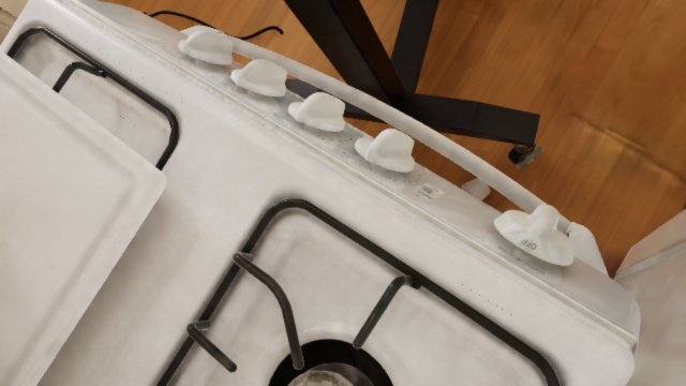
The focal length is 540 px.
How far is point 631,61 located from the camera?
123.4 cm

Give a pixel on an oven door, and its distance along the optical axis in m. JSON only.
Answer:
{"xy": [479, 171], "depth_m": 0.516}

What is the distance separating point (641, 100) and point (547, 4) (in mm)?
328

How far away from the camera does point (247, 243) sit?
0.39 meters

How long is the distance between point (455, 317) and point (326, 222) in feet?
0.35

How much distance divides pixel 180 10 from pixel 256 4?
27.0 cm

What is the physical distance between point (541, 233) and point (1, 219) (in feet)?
1.33

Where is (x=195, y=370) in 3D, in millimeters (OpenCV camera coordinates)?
(-110, 133, 402)

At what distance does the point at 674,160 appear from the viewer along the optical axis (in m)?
1.16

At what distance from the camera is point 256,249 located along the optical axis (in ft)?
1.31

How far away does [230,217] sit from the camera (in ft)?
1.32

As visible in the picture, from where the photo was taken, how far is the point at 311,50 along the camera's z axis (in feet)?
4.96

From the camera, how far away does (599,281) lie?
385 mm

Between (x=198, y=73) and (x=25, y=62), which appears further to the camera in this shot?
(x=25, y=62)

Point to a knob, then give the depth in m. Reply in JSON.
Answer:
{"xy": [546, 237], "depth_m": 0.363}

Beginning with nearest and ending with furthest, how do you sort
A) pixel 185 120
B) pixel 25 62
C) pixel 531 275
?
1. pixel 531 275
2. pixel 185 120
3. pixel 25 62

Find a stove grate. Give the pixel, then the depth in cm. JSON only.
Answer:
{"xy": [509, 339], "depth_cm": 32.0}

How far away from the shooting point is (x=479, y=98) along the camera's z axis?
132.6cm

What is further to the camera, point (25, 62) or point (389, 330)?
point (25, 62)

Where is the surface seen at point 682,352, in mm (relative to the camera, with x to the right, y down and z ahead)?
(240, 113, 381)
